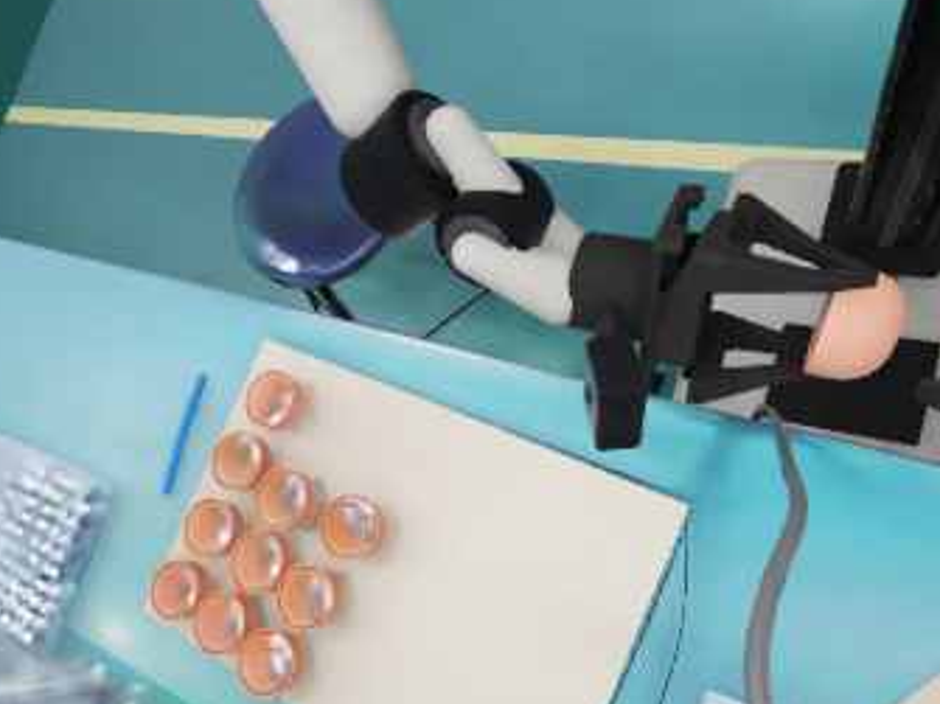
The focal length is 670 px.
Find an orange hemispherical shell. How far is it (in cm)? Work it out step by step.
Location: (857, 315)
Opposite edges: (841, 378), (871, 289)
Span in pixels = √((871 - 841)² + (378 - 289)²) = 94 px
Real span ≈ 4.5 cm
Distance from the camera = focal length × real span / span in pixels = 670 × 4.5 / 94 = 32.1 cm
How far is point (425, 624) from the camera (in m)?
0.56
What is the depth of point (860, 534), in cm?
44.9
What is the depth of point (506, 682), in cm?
51.9
